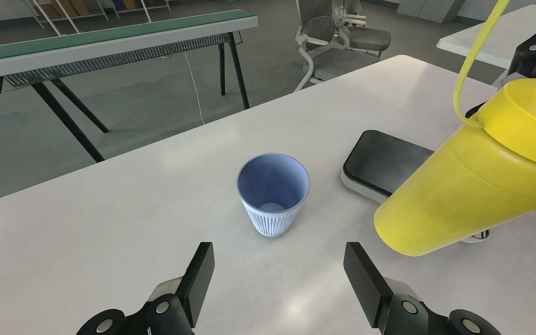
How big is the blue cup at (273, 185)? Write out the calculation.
Physical size ≈ 9.0 cm
Edges: (258, 154), (292, 221)
Size in pixels = √((292 − 258)² + (221 − 154)²) = 75 px
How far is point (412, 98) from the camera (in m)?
0.51
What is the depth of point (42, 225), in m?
0.29
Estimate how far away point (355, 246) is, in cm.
11.3
